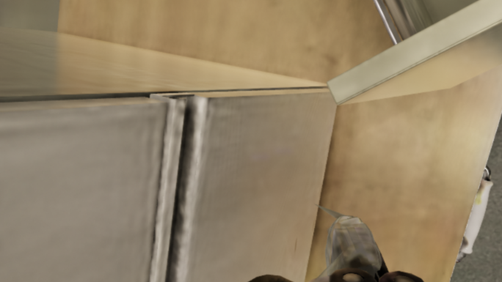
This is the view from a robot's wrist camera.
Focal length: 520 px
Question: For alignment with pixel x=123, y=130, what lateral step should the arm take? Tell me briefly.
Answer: Laterally, pixel x=123, y=130 lies away from the gripper tips by 9.9 cm left.

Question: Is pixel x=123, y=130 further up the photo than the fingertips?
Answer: Yes.

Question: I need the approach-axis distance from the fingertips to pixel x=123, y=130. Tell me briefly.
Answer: The approach-axis offset between the TCP and pixel x=123, y=130 is 11.1 cm.

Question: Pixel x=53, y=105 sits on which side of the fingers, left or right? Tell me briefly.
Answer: Measured against the claw, pixel x=53, y=105 lies left.

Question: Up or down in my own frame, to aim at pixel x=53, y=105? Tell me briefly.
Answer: In the camera picture, the vertical way to aim at pixel x=53, y=105 is up.

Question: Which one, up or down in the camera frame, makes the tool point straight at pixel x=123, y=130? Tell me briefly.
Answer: In the gripper's camera frame, the direction toward pixel x=123, y=130 is up.

